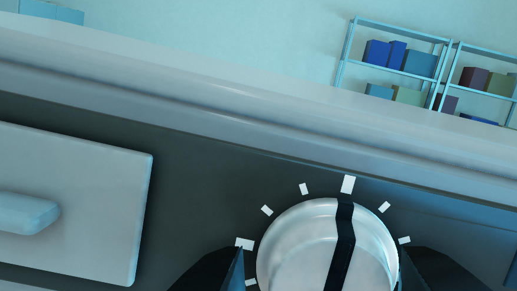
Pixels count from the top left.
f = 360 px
How much farther forward along the tool axis is the washing machine soap drawer at pixel 99,223 than the fingertips? 0.8 centimeters
What about the spot at pixel 96,236, within 10 centimeters of the jaw tips? yes
For a student exercise: find the displacement, in the gripper frame, from the fingertips to the spot at pixel 182,221. left: 4.9 centimeters, up: 1.4 centimeters, forward: 1.3 centimeters
L/R offset to the washing machine soap drawer at pixel 99,223 from the tips? left: 7.5 centimeters
Is the spot at pixel 500,196 left or right of the robot hand? right
Robot, how far forward along the tool axis is the spot at pixel 500,196 from your fingertips? 1.6 centimeters
